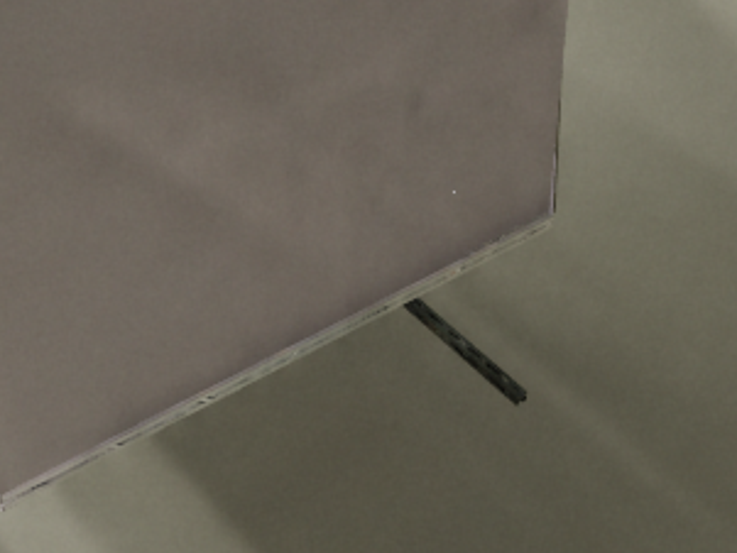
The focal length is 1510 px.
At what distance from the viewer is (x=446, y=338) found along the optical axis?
139.26 inches

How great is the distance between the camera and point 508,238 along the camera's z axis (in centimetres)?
290.6

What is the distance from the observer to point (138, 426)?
254.6cm

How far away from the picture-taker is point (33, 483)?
245.7cm

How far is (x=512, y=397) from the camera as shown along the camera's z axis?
3.396 meters

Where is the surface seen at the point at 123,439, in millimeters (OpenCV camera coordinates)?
(-411, 273, 2534)

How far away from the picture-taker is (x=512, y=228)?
115.28 inches

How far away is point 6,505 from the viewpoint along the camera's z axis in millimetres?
2447

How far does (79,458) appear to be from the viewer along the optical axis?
249.5 cm

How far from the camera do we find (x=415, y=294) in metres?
2.817
